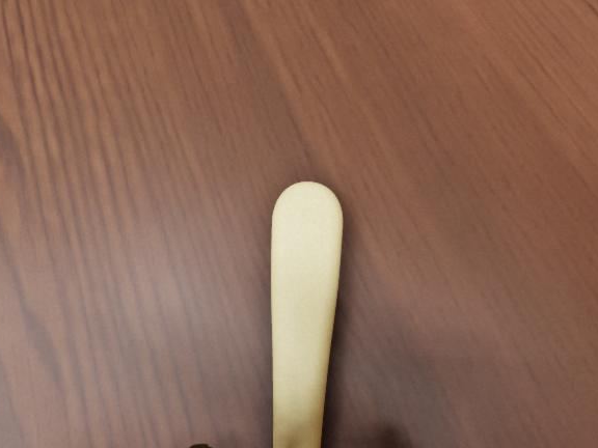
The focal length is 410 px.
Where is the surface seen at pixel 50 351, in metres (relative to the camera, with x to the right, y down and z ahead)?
(-0.071, 0.037, 0.122)

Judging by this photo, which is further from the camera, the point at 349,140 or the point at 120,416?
the point at 349,140

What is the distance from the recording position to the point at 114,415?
11.6 cm

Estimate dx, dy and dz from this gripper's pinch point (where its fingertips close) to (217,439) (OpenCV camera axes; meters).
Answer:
(-0.026, 0.004, 0.024)

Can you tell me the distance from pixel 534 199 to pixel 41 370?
0.164 metres

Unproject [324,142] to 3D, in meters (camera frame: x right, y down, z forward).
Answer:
(0.009, -0.029, 0.146)

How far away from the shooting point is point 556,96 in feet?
0.504

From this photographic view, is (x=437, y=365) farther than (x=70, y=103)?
No

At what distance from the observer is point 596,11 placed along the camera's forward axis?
0.169 metres

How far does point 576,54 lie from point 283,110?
0.122 meters

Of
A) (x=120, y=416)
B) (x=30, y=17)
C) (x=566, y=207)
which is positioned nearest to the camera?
(x=120, y=416)

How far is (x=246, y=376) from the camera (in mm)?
119

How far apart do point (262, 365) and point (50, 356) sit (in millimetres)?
61

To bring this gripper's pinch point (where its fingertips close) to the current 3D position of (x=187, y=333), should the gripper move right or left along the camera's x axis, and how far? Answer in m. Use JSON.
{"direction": "left", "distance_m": 0.037}

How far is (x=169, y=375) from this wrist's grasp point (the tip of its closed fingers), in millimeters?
51

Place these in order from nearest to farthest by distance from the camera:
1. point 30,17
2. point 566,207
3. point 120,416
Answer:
point 120,416, point 566,207, point 30,17

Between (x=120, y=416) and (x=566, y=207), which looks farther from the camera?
(x=566, y=207)

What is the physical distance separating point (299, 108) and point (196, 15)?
0.060 m

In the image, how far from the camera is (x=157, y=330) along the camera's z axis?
0.406ft

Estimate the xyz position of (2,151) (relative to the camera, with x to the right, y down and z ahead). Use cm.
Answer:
(-10.1, -2.5, 14.4)

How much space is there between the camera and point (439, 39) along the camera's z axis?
0.535ft

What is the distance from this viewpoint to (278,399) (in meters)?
0.110

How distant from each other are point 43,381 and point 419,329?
0.110m

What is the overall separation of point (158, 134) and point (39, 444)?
0.099 m

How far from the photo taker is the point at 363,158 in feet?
0.473

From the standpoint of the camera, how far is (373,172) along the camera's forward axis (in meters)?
0.142
